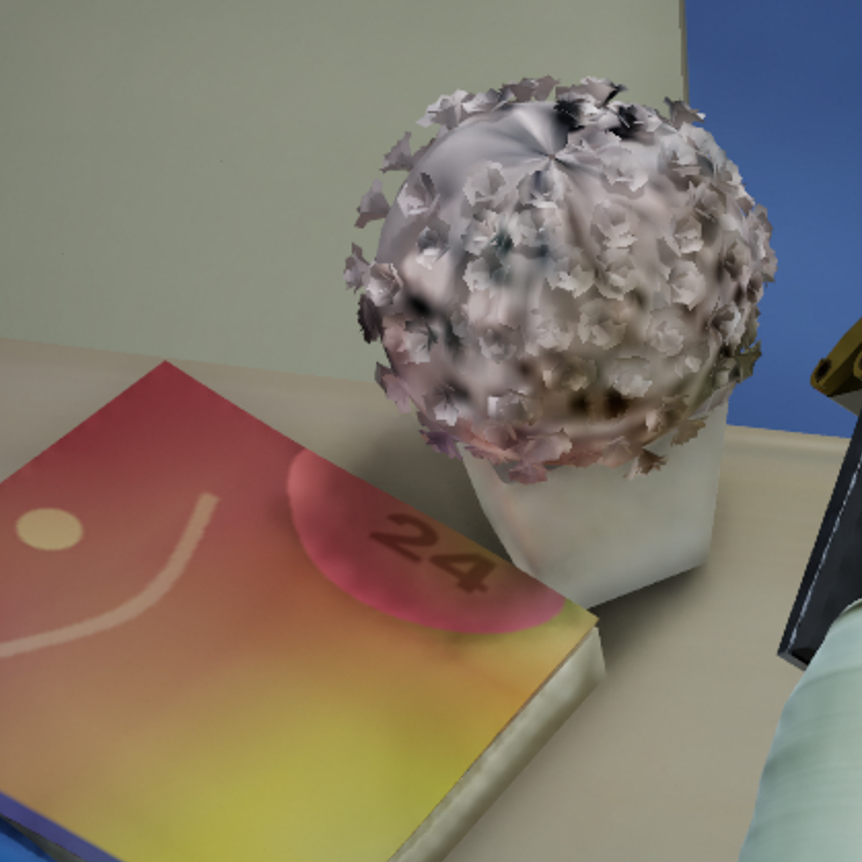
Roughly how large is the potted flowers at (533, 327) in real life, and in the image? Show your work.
Actual size ≈ 12.5 cm
Opposite edges: (343, 279), (742, 381)
Apparent size = √((742 − 343)² + (381 − 279)²) = 412 px
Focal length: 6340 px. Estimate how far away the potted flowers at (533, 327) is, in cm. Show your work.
Depth = focal length × actual size ÷ apparent size = 6340 × 12.5 ÷ 412 = 192.4 cm
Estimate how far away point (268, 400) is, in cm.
201.5
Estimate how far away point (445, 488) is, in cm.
198.6
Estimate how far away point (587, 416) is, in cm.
185.5
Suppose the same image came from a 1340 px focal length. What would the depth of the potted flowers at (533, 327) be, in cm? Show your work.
Depth = focal length × actual size ÷ apparent size = 1340 × 12.5 ÷ 412 = 40.7 cm
